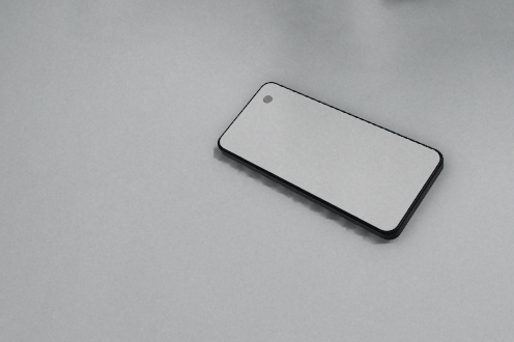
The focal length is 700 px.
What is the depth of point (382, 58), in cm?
57.3
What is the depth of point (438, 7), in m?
0.588
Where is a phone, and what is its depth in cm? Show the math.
Location: (326, 158)
Opposite edges: (244, 107), (422, 201)
Span in pixels = √((422 − 244)² + (201 − 107)²) = 201 px
Physical span ≈ 15.9 cm
Distance from the camera = focal length × physical span ÷ span in pixels = 700 × 15.9 ÷ 201 = 55.4 cm
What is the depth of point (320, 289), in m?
0.467
